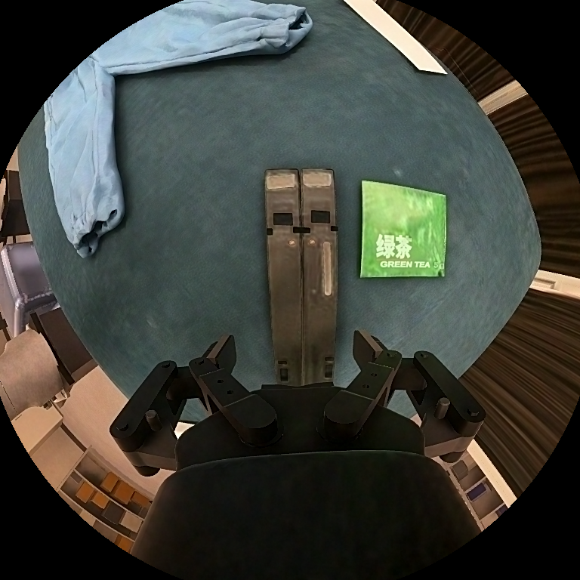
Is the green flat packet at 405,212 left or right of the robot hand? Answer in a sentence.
In this image, the green flat packet at 405,212 sits on the gripper's right.

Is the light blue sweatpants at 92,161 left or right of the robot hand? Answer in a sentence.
In this image, the light blue sweatpants at 92,161 sit on the gripper's left.

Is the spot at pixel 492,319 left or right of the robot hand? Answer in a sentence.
In this image, the spot at pixel 492,319 sits on the gripper's right.

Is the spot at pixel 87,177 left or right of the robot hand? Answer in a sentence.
In this image, the spot at pixel 87,177 sits on the gripper's left.

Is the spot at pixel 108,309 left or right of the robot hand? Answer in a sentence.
In this image, the spot at pixel 108,309 sits on the gripper's left.

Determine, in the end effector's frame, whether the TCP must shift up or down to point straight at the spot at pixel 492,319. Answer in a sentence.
In the tool frame, pointing straight at the spot at pixel 492,319 requires the gripper to move down.

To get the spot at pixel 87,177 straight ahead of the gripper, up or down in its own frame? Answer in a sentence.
For pointing at the spot at pixel 87,177, the required vertical shift in the gripper frame is up.

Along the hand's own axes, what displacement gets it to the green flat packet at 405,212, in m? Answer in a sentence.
The TCP reaches the green flat packet at 405,212 after a tool-frame translation of 0.102 m right, 0.105 m up and 0.033 m forward.

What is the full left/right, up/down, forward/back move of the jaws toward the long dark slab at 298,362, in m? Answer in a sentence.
The end effector reaches the long dark slab at 298,362 with its fingertips after moving 0.005 m right, 0.035 m down and 0.032 m forward.

